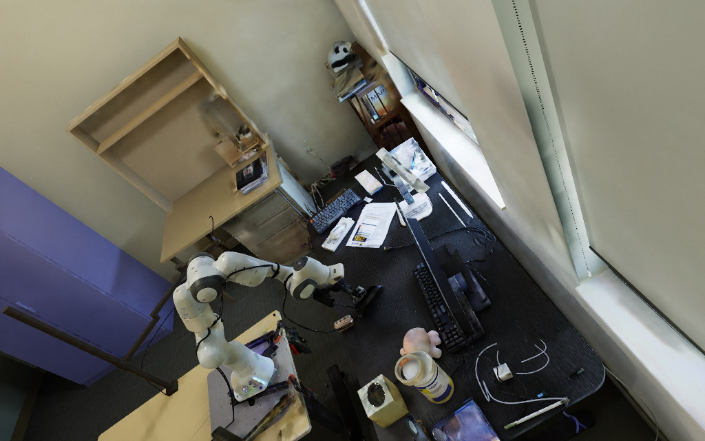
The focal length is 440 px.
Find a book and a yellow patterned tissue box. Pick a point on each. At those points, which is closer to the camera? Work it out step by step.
Book: pixel (340, 83), depth ≈ 293.6 cm
Yellow patterned tissue box: pixel (388, 399), depth ≈ 153.2 cm
Compare the depths: 153.2 < 293.6
Closer: yellow patterned tissue box
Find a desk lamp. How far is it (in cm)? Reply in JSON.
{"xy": [401, 171], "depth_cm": 188.6}
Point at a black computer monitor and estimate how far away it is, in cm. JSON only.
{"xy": [445, 266], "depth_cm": 161.5}
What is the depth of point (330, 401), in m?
2.65
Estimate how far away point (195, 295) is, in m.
1.51
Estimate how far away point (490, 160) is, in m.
1.64
